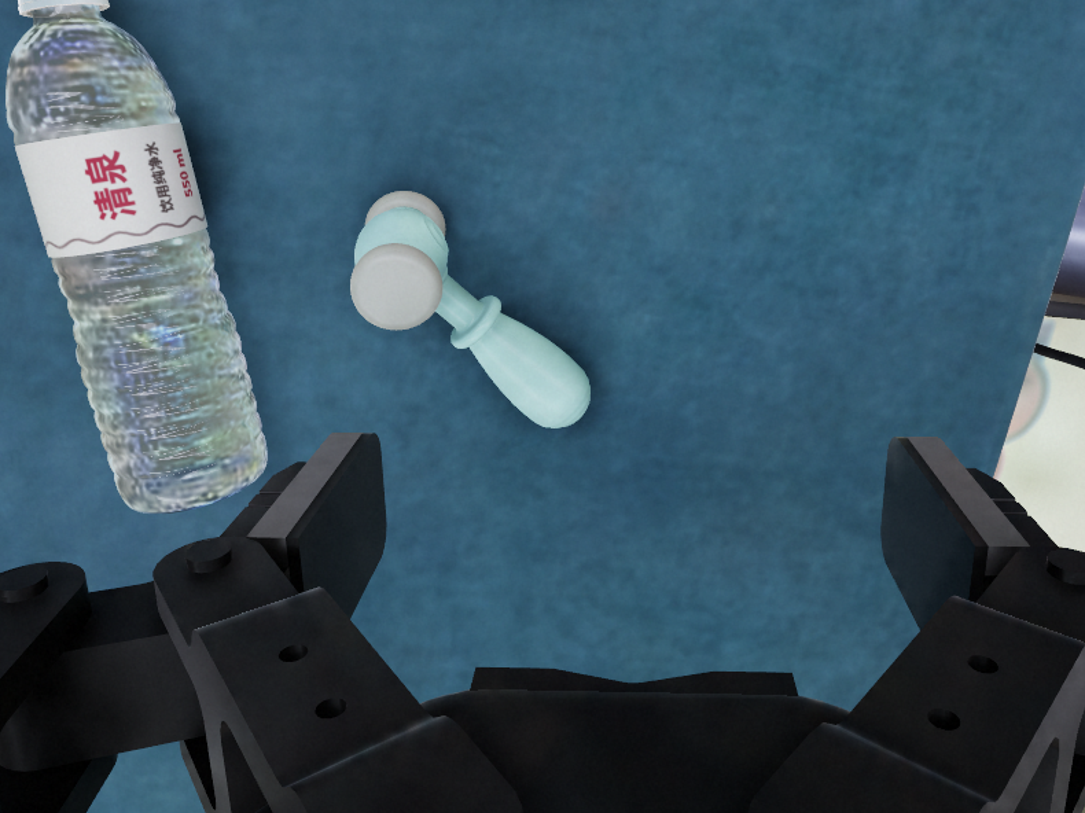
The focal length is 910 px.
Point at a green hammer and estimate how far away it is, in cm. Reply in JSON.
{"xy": [389, 269], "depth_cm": 33.3}
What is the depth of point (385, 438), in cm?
43.3
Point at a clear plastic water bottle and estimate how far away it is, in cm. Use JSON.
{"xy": [128, 195], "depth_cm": 35.1}
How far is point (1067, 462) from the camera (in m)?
0.727
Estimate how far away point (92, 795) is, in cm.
10.2
